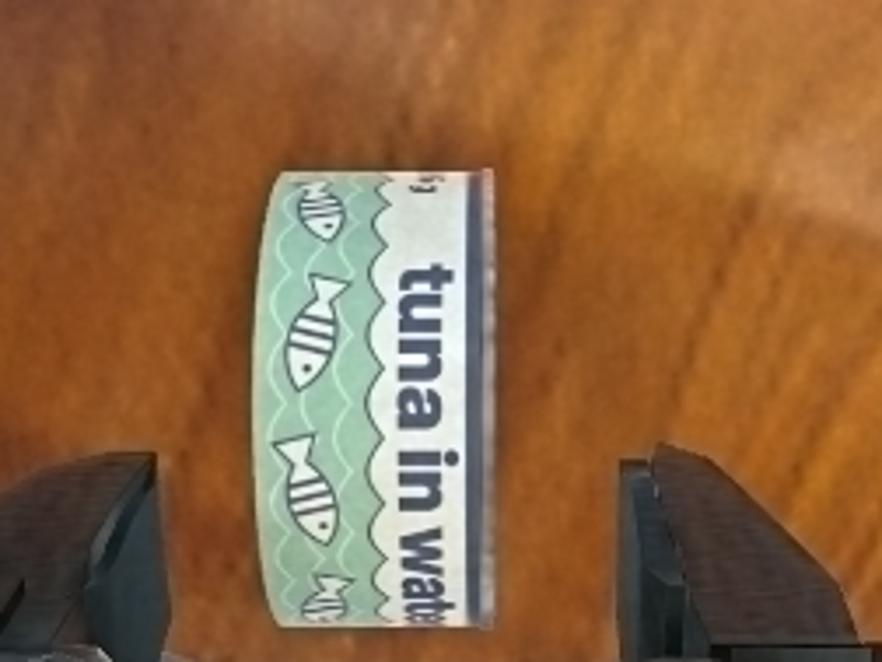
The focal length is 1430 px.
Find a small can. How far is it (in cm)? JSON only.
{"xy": [400, 467], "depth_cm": 17.4}
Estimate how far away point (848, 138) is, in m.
0.226
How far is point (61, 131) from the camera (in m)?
0.225
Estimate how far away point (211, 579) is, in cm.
25.4
